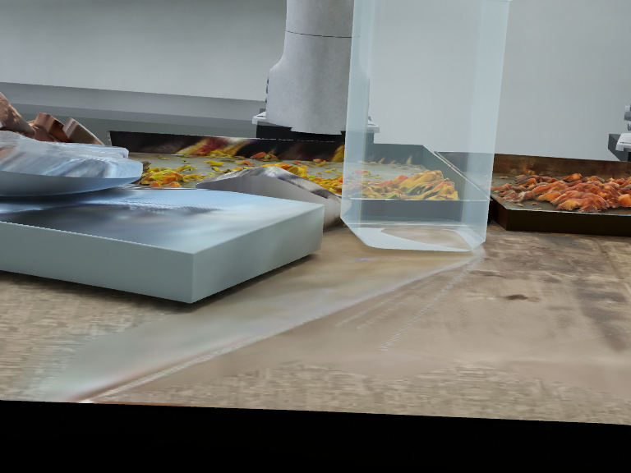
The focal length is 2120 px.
Measured from the camera, pixel <177, 287> is 203 centimeters away.
As for the crumpled plastic wrap at <71, 174> and pixel <527, 429>, the farther away is the crumpled plastic wrap at <71, 174>.
The range from the camera to pixel <626, 222> is 247 centimeters.
In the comparison between the clear plastic container at <431, 144> and pixel <324, 181>, the closer to the camera is the clear plastic container at <431, 144>.
Relative to the camera, pixel <216, 250> sits at a depth of 206 centimeters.
As the crow flies, the clear plastic container at <431, 144> to pixel <86, 142> is 49 centimeters.
The distance between the lens and pixel <86, 142> is 254 centimeters.
In this image, the depth of pixel <140, 165> is roughly 228 centimeters.
